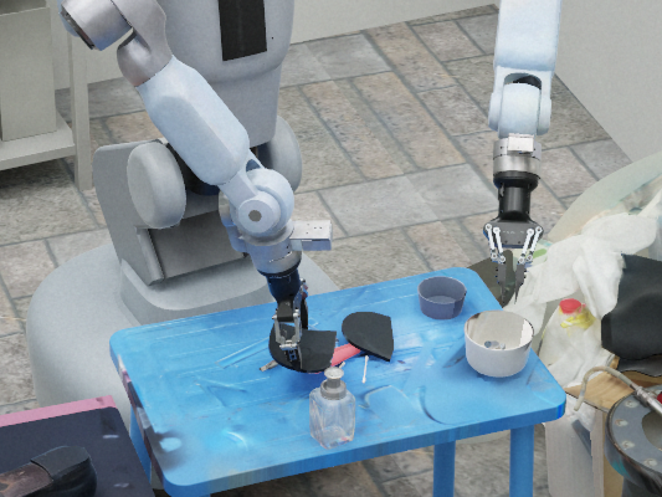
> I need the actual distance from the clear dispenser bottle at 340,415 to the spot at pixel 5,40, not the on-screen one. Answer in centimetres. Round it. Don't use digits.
one hundred sixty-six centimetres
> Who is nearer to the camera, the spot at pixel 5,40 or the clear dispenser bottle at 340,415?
the clear dispenser bottle at 340,415
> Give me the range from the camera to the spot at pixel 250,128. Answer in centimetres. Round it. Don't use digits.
three hundred fifty-three centimetres
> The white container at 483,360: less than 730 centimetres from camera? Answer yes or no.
yes
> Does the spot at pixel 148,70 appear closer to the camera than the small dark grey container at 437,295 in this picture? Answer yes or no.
yes
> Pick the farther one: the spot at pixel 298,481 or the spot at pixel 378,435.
the spot at pixel 298,481
